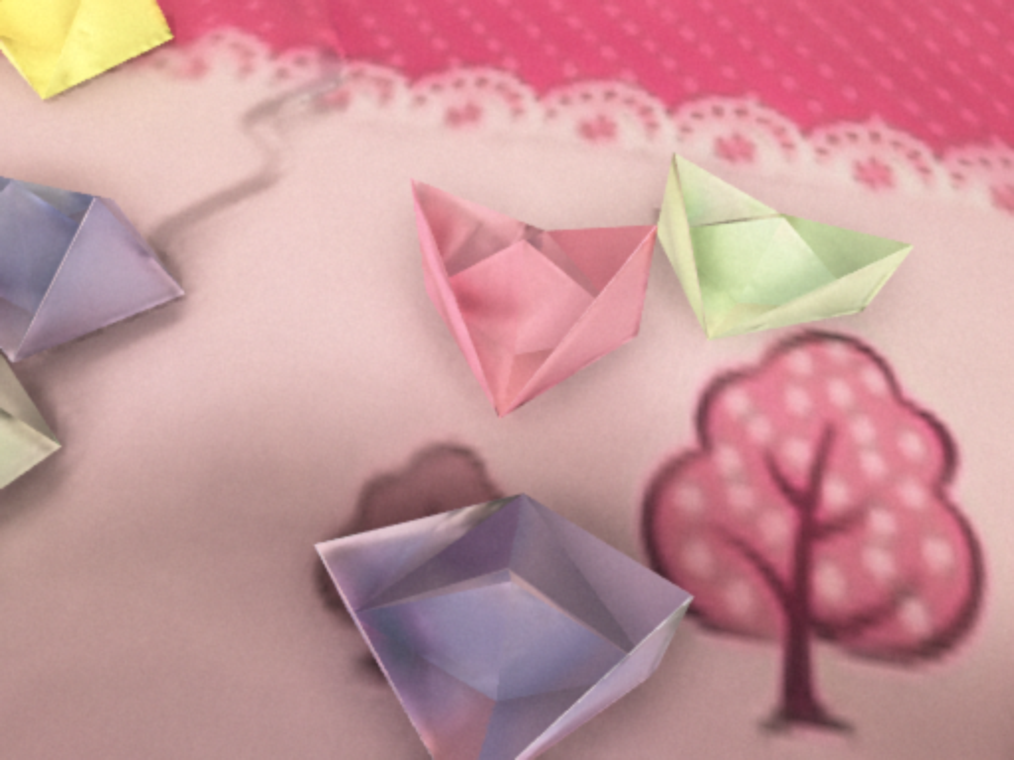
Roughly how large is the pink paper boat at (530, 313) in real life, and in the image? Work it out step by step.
Physical span ≈ 4.7 cm
Edge pixels: (428, 293), (637, 334)
Span in pixels = sqrt((637 - 428)^2 + (334 - 293)^2) = 213 px
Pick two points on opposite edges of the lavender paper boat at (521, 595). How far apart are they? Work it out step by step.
Physical span ≈ 4.3 cm
Edge pixels: (384, 674), (609, 546)
Span in pixels = sqrt((609 - 384)^2 + (674 - 546)^2) = 259 px
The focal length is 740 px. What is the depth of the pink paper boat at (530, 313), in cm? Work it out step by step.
Distance = focal length * physical span / span in pixels = 740 * 4.7 / 213 = 16.3 cm
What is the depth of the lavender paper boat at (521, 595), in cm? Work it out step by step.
Distance = focal length * physical span / span in pixels = 740 * 4.3 / 259 = 12.3 cm
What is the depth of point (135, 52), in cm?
20.8
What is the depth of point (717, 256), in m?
0.17
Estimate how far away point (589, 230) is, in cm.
16.1
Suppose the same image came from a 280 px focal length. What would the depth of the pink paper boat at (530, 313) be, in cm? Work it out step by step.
Distance = focal length * physical span / span in pixels = 280 * 4.7 / 213 = 6.2 cm
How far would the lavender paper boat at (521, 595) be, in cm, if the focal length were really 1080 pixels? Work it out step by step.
Distance = focal length * physical span / span in pixels = 1080 * 4.3 / 259 = 17.9 cm
